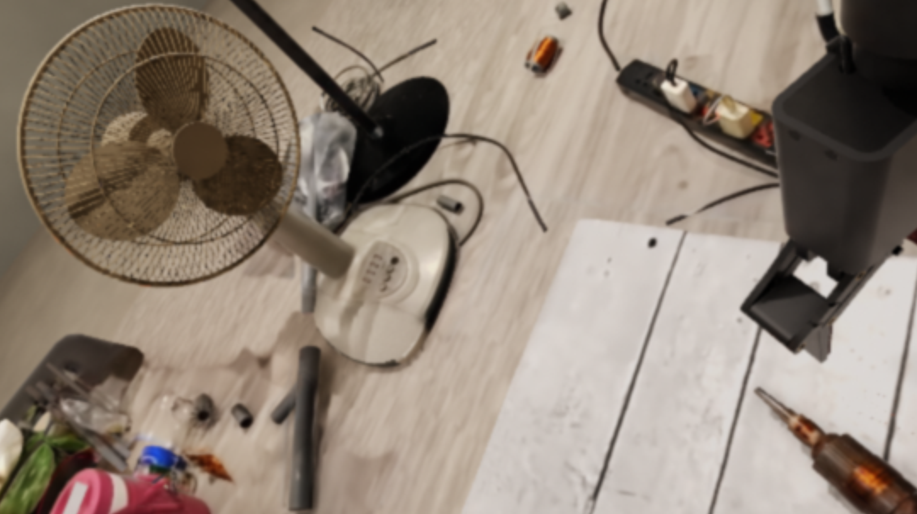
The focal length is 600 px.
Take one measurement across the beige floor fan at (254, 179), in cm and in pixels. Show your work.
True size ≈ 71.2 cm
Opposite edges: (24, 100), (456, 248)
Size in pixels = √((456 − 24)² + (248 − 100)²) = 457 px
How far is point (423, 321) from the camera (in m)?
1.060
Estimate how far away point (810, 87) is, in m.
0.225
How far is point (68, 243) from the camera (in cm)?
79.9
